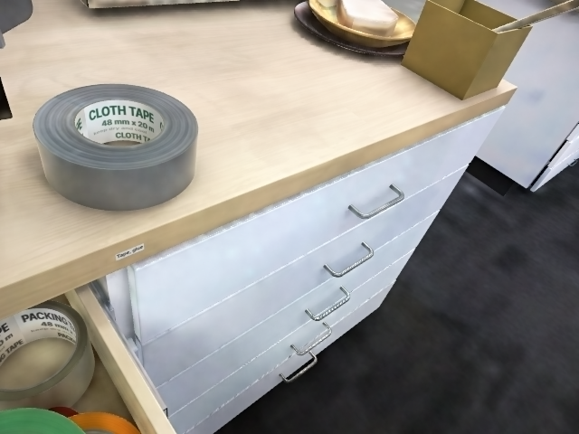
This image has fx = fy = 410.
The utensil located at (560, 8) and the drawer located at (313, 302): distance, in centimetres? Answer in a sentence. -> The real-world distance between the utensil located at (560, 8) and the drawer located at (313, 302) is approximately 62.8 cm.
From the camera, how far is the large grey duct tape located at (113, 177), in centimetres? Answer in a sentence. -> The large grey duct tape located at (113, 177) lies at roughly 33.2 cm from the camera.
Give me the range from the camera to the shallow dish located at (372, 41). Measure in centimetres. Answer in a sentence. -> From the lens, the shallow dish located at (372, 41) is about 71.5 cm away.
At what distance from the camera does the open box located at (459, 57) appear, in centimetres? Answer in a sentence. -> The camera is separated from the open box located at (459, 57) by 65.8 cm.
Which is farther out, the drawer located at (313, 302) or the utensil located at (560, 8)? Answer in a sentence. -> Of the drawer located at (313, 302) and the utensil located at (560, 8), the camera is farther from the drawer.
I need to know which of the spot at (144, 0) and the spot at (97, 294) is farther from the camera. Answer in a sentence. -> Of the spot at (144, 0) and the spot at (97, 294), the one sitting further away is the spot at (144, 0).
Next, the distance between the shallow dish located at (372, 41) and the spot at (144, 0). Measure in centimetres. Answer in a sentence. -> Between the shallow dish located at (372, 41) and the spot at (144, 0), the distance is 37.7 cm.
